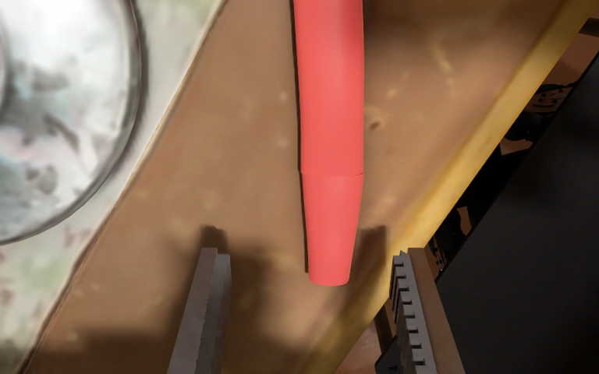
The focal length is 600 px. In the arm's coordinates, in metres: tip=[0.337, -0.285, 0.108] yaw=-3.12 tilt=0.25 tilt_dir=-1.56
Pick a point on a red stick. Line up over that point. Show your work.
Red stick: pixel (332, 114)
Going straight down, the gripper lands at: (310, 237)
Offset right in the picture ≈ 0.006 m
Offset up in the picture ≈ 0.035 m
Picture right, in the arm's axes = (cos(yaw), sin(yaw)) = (cos(-3.12), sin(-3.12)) = (-1.000, -0.022)
Picture up, in the arm's axes = (-sin(yaw), cos(yaw)) = (0.022, -1.000)
Move = offset right × picture right + offset up × picture up = 0.006 × (-1.000, -0.022) + 0.035 × (0.022, -1.000) = (-0.005, -0.035) m
New position = tip + move = (0.337, -0.285) + (-0.005, -0.035) = (0.332, -0.320) m
Distance to move = √((-0.005)² + (-0.035)²) = 0.035 m
Lined up before the move (within 0.02 m)? 0.035 ≥ 0.02, so no
